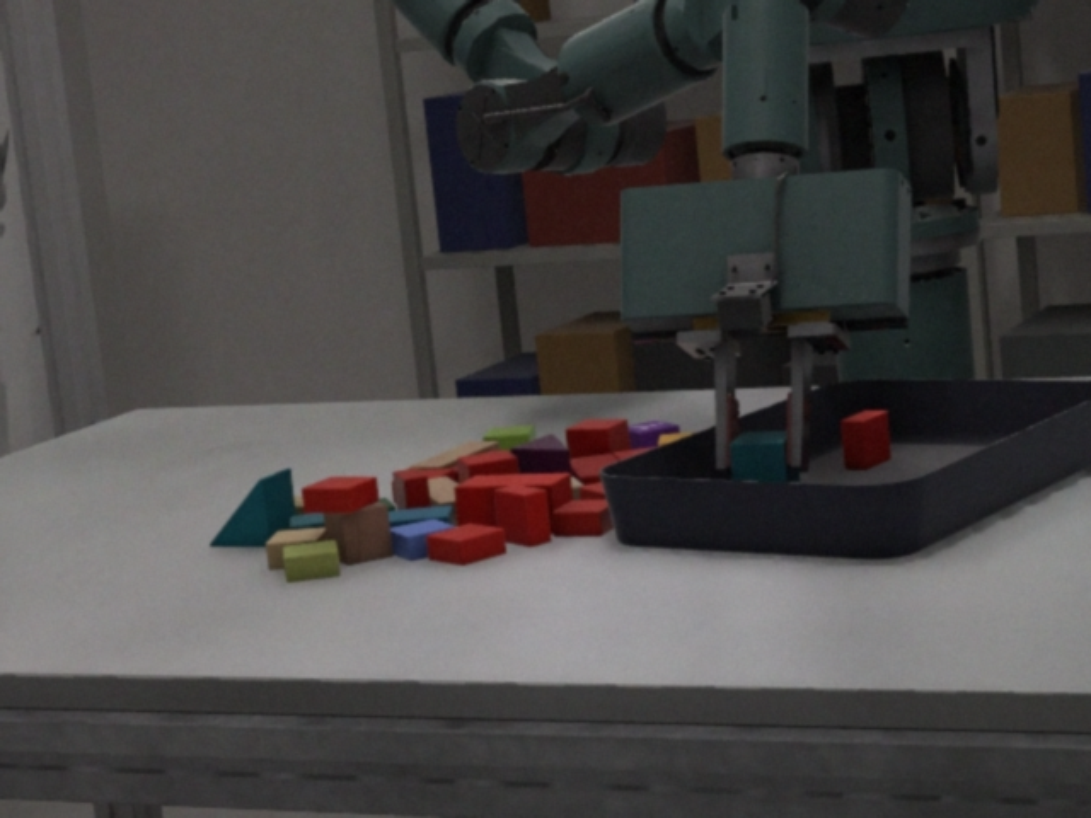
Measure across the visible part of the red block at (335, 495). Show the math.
Actual size ≈ 4.1 cm
Edge pixels: (302, 495), (378, 495)
Size in pixels = 378 - 302 = 76 px
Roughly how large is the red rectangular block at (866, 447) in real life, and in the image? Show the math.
Actual size ≈ 3.3 cm
Edge pixels: (863, 412), (868, 468)
Size in pixels = sqrt((868 - 863)^2 + (468 - 412)^2) = 56 px
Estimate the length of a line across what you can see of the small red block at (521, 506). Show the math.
Actual size ≈ 3.3 cm
Edge pixels: (519, 485), (526, 546)
Size in pixels = sqrt((526 - 519)^2 + (546 - 485)^2) = 61 px
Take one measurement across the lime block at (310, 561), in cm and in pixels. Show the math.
Actual size ≈ 2.8 cm
Edge pixels: (284, 564), (339, 558)
Size in pixels = sqrt((339 - 284)^2 + (564 - 558)^2) = 55 px
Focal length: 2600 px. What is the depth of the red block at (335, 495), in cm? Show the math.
Distance = focal length * actual size / size in pixels = 2600 * 4.1 / 76 = 140.3 cm
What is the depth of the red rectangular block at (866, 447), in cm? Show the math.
Distance = focal length * actual size / size in pixels = 2600 * 3.3 / 56 = 153.2 cm
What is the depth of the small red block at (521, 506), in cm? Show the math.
Distance = focal length * actual size / size in pixels = 2600 * 3.3 / 61 = 140.7 cm
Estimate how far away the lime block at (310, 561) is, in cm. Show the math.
Distance = focal length * actual size / size in pixels = 2600 * 2.8 / 55 = 132.4 cm
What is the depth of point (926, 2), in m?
1.782
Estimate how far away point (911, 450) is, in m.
1.517
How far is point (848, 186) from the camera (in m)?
1.370
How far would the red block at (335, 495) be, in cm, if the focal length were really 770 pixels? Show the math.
Distance = focal length * actual size / size in pixels = 770 * 4.1 / 76 = 41.5 cm
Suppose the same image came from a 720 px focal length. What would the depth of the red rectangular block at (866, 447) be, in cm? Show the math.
Distance = focal length * actual size / size in pixels = 720 * 3.3 / 56 = 42.4 cm
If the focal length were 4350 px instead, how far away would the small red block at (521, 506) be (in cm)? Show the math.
Distance = focal length * actual size / size in pixels = 4350 * 3.3 / 61 = 235.3 cm
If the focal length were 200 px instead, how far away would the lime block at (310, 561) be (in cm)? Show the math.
Distance = focal length * actual size / size in pixels = 200 * 2.8 / 55 = 10.2 cm
